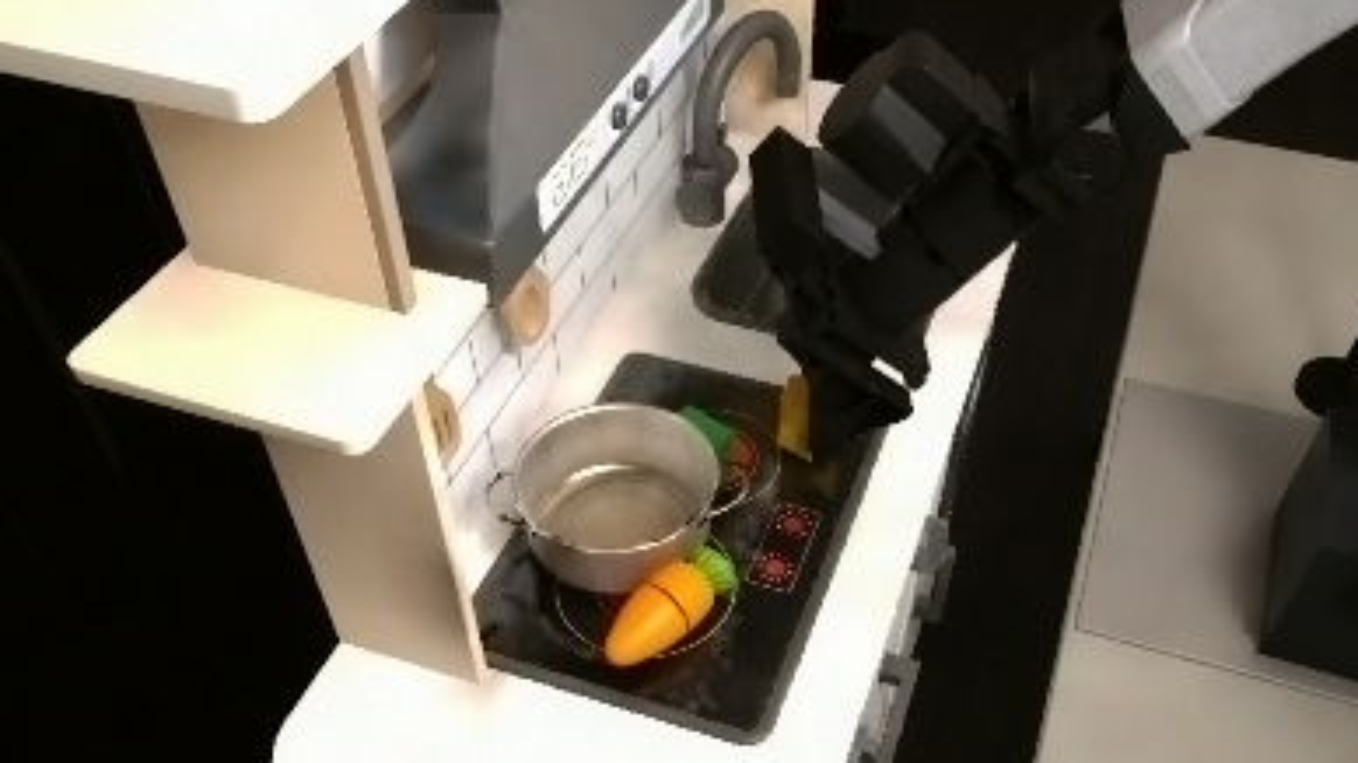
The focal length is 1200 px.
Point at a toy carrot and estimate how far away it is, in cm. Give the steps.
Pixel: (652, 631)
Opposite edges: (609, 664), (671, 602)
Span in pixels = sqrt((671 - 609)^2 + (664 - 602)^2) = 88 px
Real span: about 4.8 cm
Depth = focal length * real span / span in pixels = 1200 * 4.8 / 88 = 65.5 cm
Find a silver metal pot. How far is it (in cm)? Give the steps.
Pixel: (582, 477)
Opposite edges: (543, 566), (689, 420)
Span in pixels = sqrt((689 - 543)^2 + (566 - 420)^2) = 206 px
Real span: about 12.5 cm
Depth = focal length * real span / span in pixels = 1200 * 12.5 / 206 = 72.8 cm
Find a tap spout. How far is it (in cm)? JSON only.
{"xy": [708, 106], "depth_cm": 88.7}
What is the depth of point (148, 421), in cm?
158.3
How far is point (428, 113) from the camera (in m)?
0.49
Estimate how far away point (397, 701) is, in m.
0.67
